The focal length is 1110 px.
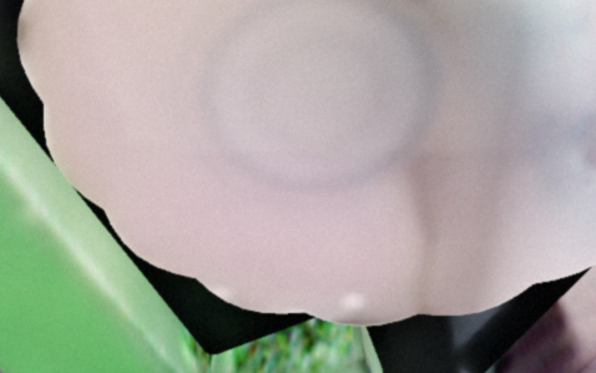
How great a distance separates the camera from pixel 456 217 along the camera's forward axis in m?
0.089

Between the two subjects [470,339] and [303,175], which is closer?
[303,175]

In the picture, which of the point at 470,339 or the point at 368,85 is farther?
the point at 470,339

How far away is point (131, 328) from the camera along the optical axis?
92mm

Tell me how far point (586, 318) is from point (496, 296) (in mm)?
10

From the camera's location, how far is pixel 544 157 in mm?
86

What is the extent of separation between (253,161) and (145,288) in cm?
2.0

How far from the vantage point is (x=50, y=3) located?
0.076m

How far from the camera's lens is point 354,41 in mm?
79

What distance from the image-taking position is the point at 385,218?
8.8 cm

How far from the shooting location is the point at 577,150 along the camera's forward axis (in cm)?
8.6

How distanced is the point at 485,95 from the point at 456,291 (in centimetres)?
1.9

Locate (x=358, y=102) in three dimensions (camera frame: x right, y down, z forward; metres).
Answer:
(0.004, -0.006, 0.082)

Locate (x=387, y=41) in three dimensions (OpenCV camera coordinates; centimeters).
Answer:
(0.6, -1.0, 7.9)

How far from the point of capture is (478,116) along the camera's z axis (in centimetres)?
8.3

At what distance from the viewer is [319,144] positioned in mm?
84

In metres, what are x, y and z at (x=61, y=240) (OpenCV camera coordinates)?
(-0.019, 0.004, 0.086)
